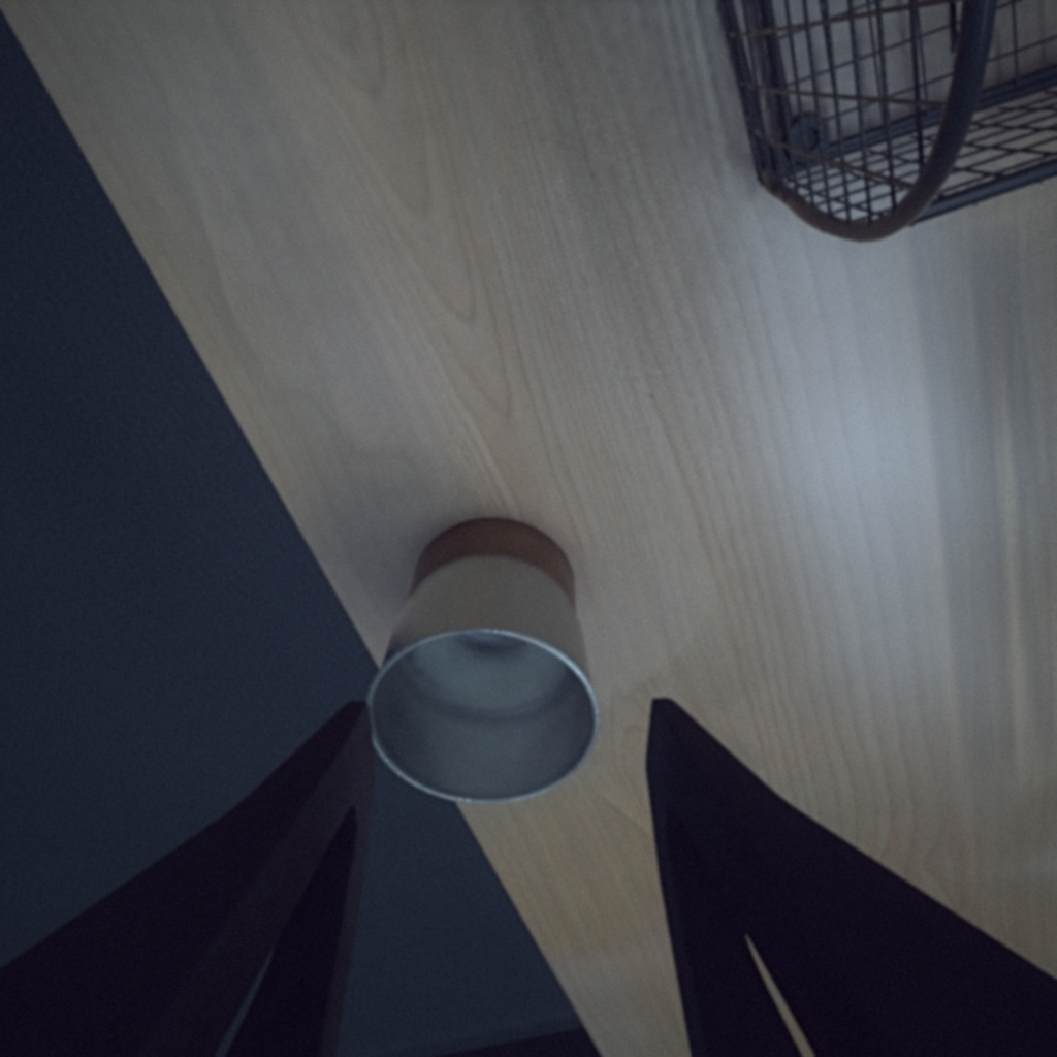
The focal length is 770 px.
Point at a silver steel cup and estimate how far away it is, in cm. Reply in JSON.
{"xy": [451, 707], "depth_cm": 31.0}
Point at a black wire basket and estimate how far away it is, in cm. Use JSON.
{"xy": [813, 131], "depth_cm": 23.7}
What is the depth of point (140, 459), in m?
0.949
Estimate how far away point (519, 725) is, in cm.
30.6
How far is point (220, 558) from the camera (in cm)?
101.9
